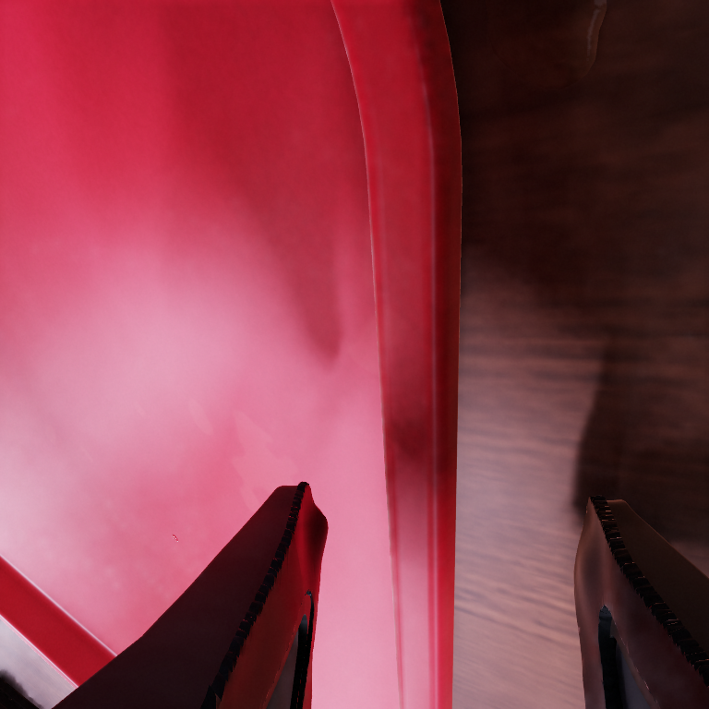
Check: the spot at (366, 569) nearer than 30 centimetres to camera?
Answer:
Yes
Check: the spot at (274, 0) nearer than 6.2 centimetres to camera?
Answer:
No
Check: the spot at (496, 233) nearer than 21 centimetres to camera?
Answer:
Yes
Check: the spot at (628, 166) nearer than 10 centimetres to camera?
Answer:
Yes
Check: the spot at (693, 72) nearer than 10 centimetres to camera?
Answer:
Yes
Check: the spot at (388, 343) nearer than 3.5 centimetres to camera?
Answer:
No
